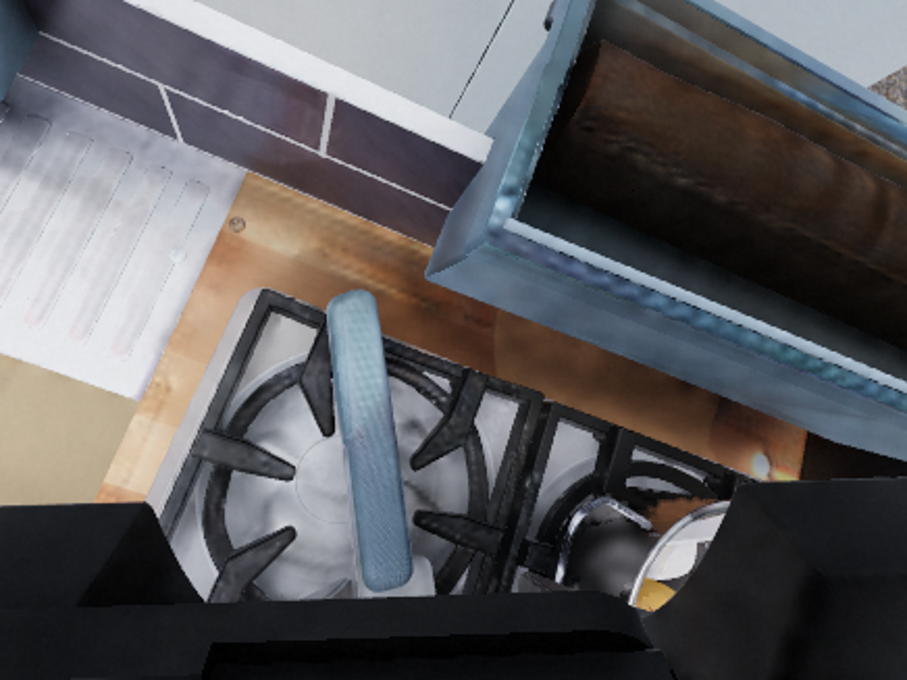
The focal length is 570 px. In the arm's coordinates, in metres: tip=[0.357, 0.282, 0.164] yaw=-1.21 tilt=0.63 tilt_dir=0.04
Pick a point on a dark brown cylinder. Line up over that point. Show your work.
Dark brown cylinder: pixel (808, 215)
Spot straight below the gripper: (393, 538)
Error right in the picture ≈ 0.098 m
Error up in the picture ≈ 0.096 m
Picture right, in the arm's axes = (cos(yaw), sin(yaw)) = (cos(-1.21), sin(-1.21)) = (0.353, -0.936)
Picture up, in the arm's axes = (-sin(yaw), cos(yaw)) = (0.936, 0.353)
Move = error right × picture right + error up × picture up = 0.098 × (0.353, -0.936) + 0.096 × (0.936, 0.353) = (0.124, -0.058) m
New position = tip + move = (0.357, 0.282) + (0.124, -0.058) = (0.481, 0.224) m
Length of the move = √(0.124² + (-0.058)²) = 0.137 m
Lined up before the move (within 0.02 m)? 0.137 ≥ 0.02, so no
